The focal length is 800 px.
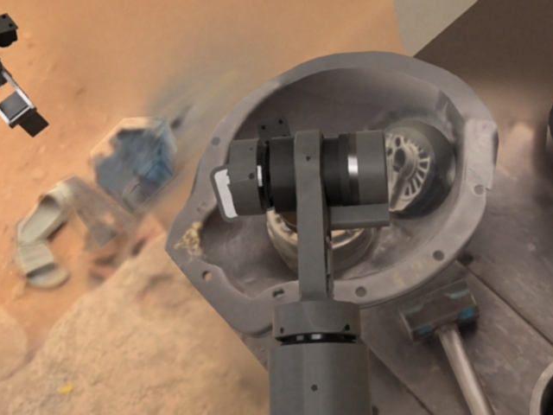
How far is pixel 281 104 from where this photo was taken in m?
0.907

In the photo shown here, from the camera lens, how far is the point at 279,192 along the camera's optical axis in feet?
1.512

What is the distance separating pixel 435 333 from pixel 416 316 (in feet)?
0.103

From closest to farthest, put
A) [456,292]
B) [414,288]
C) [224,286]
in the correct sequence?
[414,288]
[224,286]
[456,292]

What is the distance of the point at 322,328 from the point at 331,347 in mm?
12

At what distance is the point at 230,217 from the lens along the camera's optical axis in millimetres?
615

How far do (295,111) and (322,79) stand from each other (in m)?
0.053

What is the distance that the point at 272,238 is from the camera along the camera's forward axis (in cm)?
87.1

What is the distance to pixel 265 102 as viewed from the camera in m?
0.893

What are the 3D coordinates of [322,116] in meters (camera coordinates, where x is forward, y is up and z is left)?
(0.940, 0.108, -0.055)

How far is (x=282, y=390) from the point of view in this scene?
1.391 ft

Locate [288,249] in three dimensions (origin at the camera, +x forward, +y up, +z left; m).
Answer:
(0.842, -0.044, -0.012)

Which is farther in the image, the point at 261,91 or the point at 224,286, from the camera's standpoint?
the point at 261,91

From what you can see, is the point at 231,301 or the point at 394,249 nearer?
the point at 231,301

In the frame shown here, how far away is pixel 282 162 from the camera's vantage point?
459 mm

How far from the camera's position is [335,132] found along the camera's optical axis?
0.958m

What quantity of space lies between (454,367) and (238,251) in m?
0.272

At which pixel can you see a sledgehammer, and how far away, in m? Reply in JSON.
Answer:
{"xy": [435, 316], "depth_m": 0.879}
